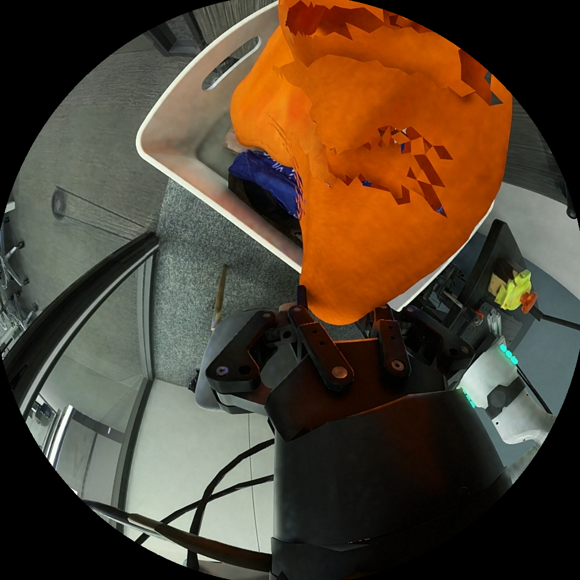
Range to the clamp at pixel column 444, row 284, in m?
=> 0.300
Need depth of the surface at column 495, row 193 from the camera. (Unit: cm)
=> 3.6
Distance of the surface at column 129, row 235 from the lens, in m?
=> 0.879
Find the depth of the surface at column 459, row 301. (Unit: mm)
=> 282
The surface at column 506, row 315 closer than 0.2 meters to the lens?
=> no
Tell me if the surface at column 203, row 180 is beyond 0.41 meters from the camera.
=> no
